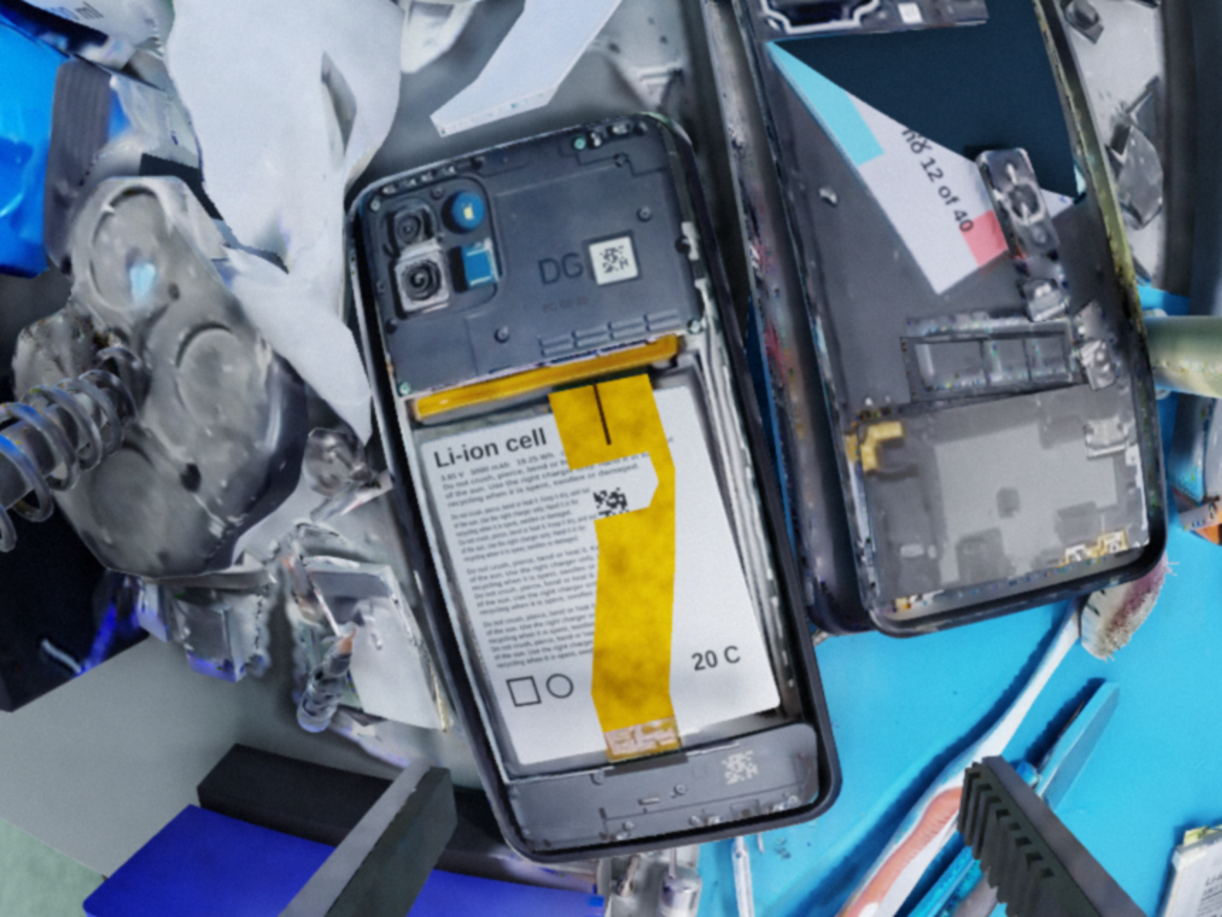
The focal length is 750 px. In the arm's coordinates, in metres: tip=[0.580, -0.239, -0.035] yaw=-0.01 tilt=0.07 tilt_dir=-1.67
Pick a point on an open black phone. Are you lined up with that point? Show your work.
Open black phone: at (634, 398)
Spot straight below the gripper: (708, 673)
Error right in the image ≈ -0.016 m
Error up in the image ≈ 0.061 m
Image right, in the arm's axes = (cos(yaw), sin(yaw)) = (cos(-0.01), sin(-0.01)) = (1.000, -0.010)
Image up, in the arm's axes = (-sin(yaw), cos(yaw)) = (0.010, 1.000)
Move = error right × image right + error up × image up = -0.016 × (1.000, -0.010) + 0.061 × (0.010, 1.000) = (-0.015, 0.061) m
Target = tip + move = (0.580, -0.239) + (-0.015, 0.061) = (0.565, -0.178) m
Distance to move = √((-0.015)² + 0.061²) = 0.063 m
Lined up (within 0.02 m)? 0.063 ≥ 0.02, so no
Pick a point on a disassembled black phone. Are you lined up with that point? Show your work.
Disassembled black phone: at (1055, 503)
Spot straight below the gripper: (708, 673)
Error right in the image ≈ 0.079 m
Error up in the image ≈ 0.038 m
Image right, in the arm's axes = (cos(yaw), sin(yaw)) = (cos(-0.01), sin(-0.01)) = (1.000, -0.010)
Image up, in the arm's axes = (-sin(yaw), cos(yaw)) = (0.010, 1.000)
Move = error right × image right + error up × image up = 0.079 × (1.000, -0.010) + 0.038 × (0.010, 1.000) = (0.079, 0.037) m
Target = tip + move = (0.580, -0.239) + (0.079, 0.037) = (0.659, -0.202) m
Distance to move = √(0.079² + 0.037²) = 0.087 m
Lined up (within 0.02 m)? 0.087 ≥ 0.02, so no
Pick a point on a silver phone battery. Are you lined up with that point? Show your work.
Silver phone battery: at (1211, 904)
Spot straight below the gripper: (708, 673)
Error right in the image ≈ 0.186 m
Error up in the image ≈ -0.123 m
Image right, in the arm's axes = (cos(yaw), sin(yaw)) = (cos(-0.01), sin(-0.01)) = (1.000, -0.010)
Image up, in the arm's axes = (-sin(yaw), cos(yaw)) = (0.010, 1.000)
Move = error right × image right + error up × image up = 0.186 × (1.000, -0.010) + (-0.123) × (0.010, 1.000) = (0.185, -0.125) m
Target = tip + move = (0.580, -0.239) + (0.185, -0.125) = (0.765, -0.364) m
Distance to move = √(0.185² + (-0.125)²) = 0.223 m
Lined up (within 0.02 m)? 0.223 ≥ 0.02, so no
